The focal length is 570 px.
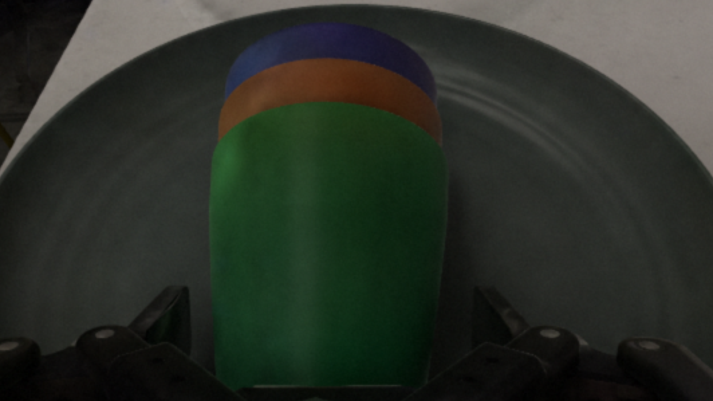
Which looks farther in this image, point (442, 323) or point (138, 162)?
point (138, 162)

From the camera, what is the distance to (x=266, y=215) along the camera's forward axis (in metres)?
0.144

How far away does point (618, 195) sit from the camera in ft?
0.734

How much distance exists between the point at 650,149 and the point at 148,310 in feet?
0.617

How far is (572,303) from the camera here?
20.1 cm

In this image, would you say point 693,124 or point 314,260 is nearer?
point 314,260

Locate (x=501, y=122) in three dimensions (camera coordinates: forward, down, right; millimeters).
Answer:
(258, -35, 66)

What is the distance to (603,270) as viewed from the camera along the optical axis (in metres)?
0.209

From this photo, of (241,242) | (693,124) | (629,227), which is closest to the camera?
(241,242)

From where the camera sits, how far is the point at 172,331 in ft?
0.492

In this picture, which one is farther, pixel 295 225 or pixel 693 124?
pixel 693 124

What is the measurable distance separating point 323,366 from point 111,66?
238mm

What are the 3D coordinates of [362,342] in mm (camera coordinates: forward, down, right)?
(132, 33, 1)

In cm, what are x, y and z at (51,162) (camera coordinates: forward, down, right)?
(21.5, -1.5, -11.8)

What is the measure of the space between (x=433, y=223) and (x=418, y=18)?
0.145 meters

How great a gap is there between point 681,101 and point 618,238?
11.0cm

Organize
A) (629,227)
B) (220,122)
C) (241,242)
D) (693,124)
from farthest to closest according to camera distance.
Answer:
(693,124) → (629,227) → (220,122) → (241,242)

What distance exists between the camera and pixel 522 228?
22.1cm

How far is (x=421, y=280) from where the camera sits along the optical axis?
148 millimetres

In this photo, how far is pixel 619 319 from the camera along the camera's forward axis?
0.642ft

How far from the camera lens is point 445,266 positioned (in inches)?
8.21

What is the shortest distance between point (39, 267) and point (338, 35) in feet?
0.431

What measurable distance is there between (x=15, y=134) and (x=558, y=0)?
5.201 feet
